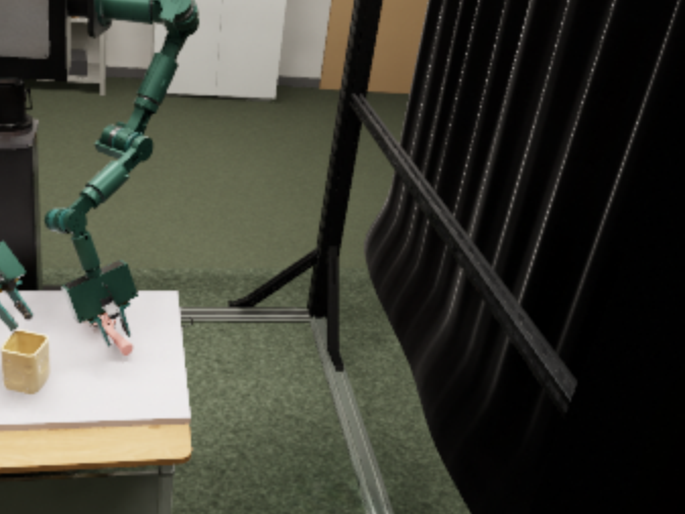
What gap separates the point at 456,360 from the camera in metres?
2.606

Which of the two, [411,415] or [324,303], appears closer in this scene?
[411,415]

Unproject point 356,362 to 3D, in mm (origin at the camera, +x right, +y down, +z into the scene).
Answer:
(52, 408, 2909)

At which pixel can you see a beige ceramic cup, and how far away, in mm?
(29, 352), 1614 mm

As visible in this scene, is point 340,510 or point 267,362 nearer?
point 340,510

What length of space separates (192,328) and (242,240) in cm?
77.3

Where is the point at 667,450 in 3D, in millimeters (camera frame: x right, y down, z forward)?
(312, 186, 754)

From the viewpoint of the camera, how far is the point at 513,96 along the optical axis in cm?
227.8

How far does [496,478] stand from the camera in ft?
7.446

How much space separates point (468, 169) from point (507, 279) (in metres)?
0.521

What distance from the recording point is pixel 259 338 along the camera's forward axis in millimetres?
2942

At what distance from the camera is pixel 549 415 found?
2082 mm

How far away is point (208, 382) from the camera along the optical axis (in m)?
2.663

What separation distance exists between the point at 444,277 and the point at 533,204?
732 millimetres

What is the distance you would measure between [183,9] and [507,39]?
1.146 meters

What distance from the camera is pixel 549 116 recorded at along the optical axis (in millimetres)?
2063

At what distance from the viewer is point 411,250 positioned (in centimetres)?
314.1

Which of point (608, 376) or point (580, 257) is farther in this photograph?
point (580, 257)
